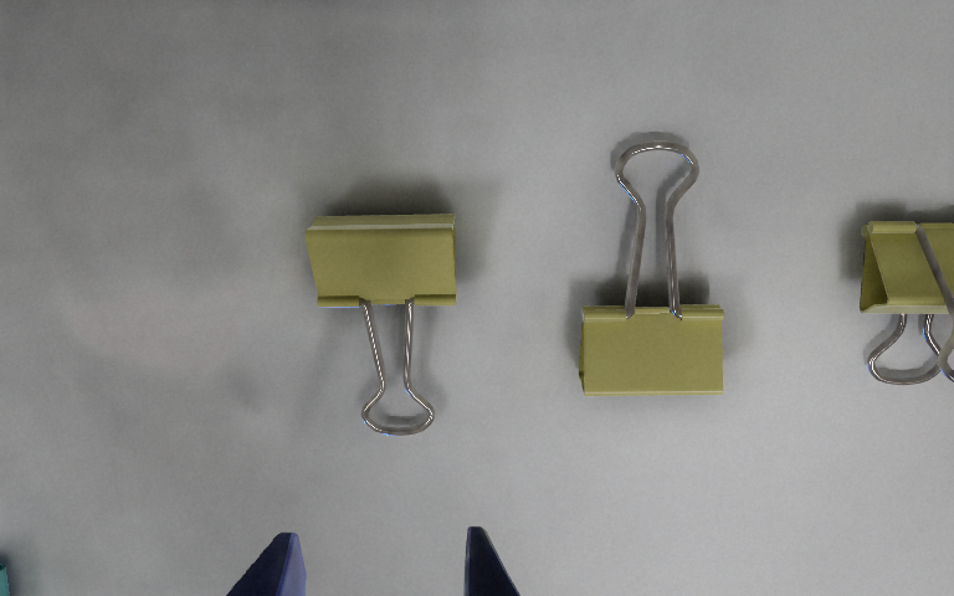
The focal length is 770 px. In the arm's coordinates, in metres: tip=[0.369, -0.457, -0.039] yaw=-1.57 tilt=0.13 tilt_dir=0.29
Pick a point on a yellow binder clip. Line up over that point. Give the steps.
Yellow binder clip: at (614, 342)
Where the gripper would land: (406, 391)
Error right in the picture ≈ 0.039 m
Error up in the picture ≈ 0.015 m
Picture right, in the arm's axes = (cos(yaw), sin(yaw)) = (cos(-1.57), sin(-1.57)) = (0.001, -1.000)
Picture up, in the arm's axes = (-sin(yaw), cos(yaw)) = (1.000, 0.001)
Move = error right * picture right + error up * picture up = 0.039 * (0.001, -1.000) + 0.015 * (1.000, 0.001) = (0.015, -0.039) m
Target = tip + move = (0.369, -0.457) + (0.015, -0.039) = (0.384, -0.496) m
Distance to move = sqrt(0.015^2 + (-0.039)^2) = 0.042 m
Lined up to begin with (within 0.02 m)? 0.042 >= 0.02, so no
